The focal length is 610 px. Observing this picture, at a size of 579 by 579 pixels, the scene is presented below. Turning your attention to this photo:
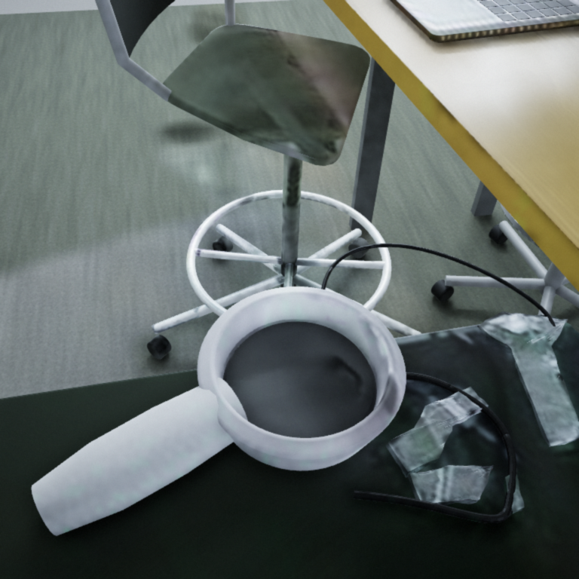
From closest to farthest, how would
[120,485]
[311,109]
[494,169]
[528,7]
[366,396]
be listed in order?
[120,485] < [366,396] < [494,169] < [528,7] < [311,109]

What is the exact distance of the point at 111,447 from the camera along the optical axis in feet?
0.86

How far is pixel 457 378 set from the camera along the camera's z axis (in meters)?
0.33

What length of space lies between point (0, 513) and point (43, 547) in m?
0.03

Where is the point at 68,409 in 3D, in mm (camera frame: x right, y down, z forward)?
(-112, 61, 309)

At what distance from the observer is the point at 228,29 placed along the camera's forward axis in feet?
4.31

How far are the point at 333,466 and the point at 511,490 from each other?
3.27 inches

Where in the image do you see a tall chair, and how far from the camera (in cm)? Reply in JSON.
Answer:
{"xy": [226, 75], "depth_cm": 118.0}

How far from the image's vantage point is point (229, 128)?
1066mm

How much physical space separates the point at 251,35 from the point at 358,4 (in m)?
0.64

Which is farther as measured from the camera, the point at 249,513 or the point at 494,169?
the point at 494,169

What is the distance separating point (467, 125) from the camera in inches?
21.50

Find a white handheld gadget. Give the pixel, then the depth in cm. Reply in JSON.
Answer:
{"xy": [300, 356], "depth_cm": 31.7}

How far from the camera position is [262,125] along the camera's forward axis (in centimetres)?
106.5

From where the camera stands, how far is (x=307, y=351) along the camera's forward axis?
320mm

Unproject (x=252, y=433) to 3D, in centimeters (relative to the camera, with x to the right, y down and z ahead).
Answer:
(-1.6, 6.3, 27.0)

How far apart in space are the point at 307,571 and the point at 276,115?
93.2 centimetres

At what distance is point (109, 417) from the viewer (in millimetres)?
307

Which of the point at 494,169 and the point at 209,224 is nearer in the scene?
the point at 494,169
